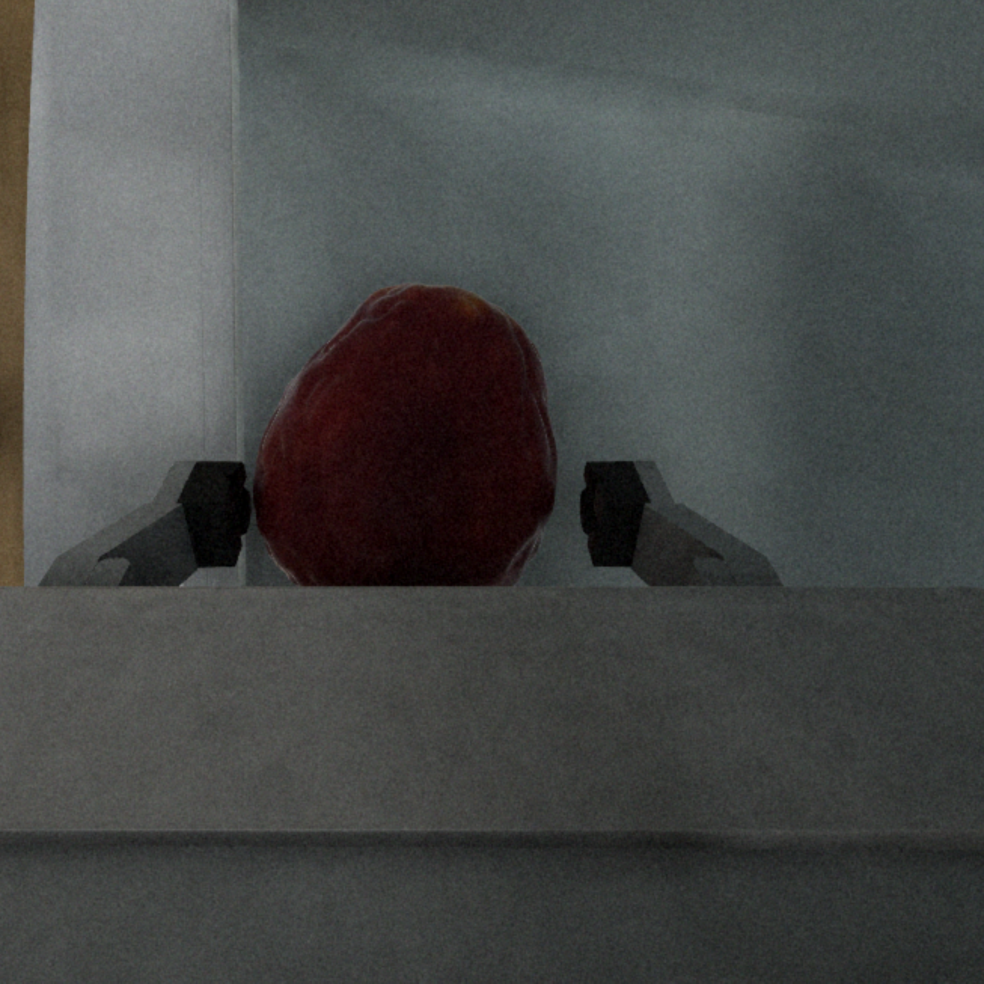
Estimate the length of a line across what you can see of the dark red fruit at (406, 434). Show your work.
True size ≈ 6.4 cm
Opposite edges: (262, 434), (554, 434)
Size in pixels = 554 - 262 = 292 px
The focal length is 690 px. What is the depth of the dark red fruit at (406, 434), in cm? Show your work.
Depth = focal length × true size / size in pixels = 690 × 6.4 / 292 = 15.1 cm
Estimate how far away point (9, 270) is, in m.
1.119
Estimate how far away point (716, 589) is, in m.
0.108
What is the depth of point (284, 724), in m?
0.088
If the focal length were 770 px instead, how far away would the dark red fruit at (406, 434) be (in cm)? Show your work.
Depth = focal length × true size / size in pixels = 770 × 6.4 / 292 = 16.9 cm
